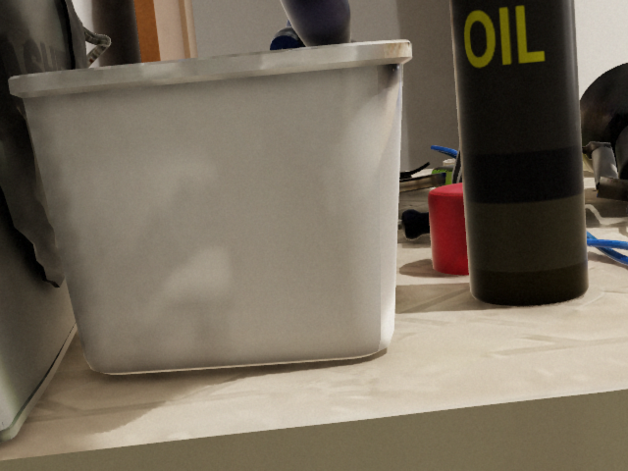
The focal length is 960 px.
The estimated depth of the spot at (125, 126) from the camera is 33.8 centimetres.
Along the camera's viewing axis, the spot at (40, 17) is 44.6 centimetres out.
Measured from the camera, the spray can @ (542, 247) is 40.6 centimetres away.
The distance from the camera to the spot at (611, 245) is 48.1 centimetres.
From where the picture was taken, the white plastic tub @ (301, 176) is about 33.8 centimetres away.
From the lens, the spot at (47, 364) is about 37.4 centimetres away.
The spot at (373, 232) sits 34.6 centimetres from the camera.
